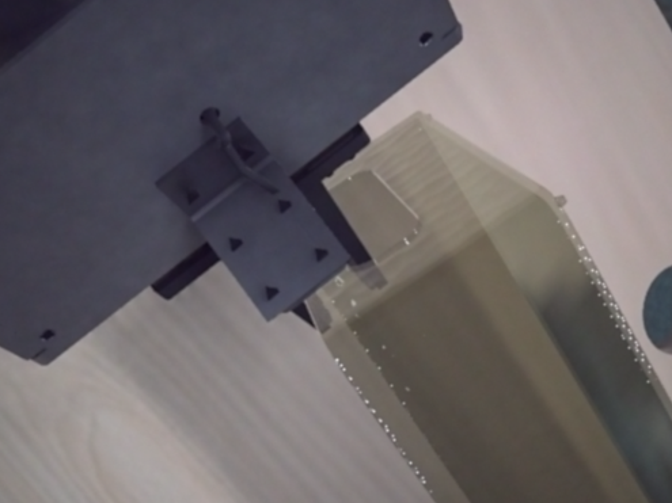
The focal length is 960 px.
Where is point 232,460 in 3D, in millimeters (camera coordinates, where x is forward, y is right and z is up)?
(430, -46, -93)

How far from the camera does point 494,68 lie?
1.525ft

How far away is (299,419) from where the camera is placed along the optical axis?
0.44 metres

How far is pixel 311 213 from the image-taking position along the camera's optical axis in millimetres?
248

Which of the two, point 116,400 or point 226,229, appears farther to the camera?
point 116,400

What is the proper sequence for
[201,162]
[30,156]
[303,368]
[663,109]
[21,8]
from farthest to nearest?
[663,109] → [303,368] → [201,162] → [30,156] → [21,8]

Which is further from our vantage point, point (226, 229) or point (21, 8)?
point (226, 229)

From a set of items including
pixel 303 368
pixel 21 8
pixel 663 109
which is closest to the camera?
pixel 21 8

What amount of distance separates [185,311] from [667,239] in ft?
0.87

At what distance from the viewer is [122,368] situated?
406 millimetres

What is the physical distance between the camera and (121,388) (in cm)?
40.7

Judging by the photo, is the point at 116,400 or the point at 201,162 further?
the point at 116,400

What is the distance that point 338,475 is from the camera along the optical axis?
17.77 inches

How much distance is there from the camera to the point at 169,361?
0.41m

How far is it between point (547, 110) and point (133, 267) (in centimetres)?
28.3

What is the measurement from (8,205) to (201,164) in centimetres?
4.7

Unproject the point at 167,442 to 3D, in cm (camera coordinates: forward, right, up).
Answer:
(41.7, -7.3, -8.3)

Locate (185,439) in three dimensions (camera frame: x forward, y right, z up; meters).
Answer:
(0.420, -0.066, -0.082)

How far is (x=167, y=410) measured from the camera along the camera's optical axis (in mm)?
416

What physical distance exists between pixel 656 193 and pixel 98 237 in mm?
354

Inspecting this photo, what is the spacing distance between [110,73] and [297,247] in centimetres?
6.6

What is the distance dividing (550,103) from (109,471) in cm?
27.2

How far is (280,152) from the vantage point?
0.26 meters
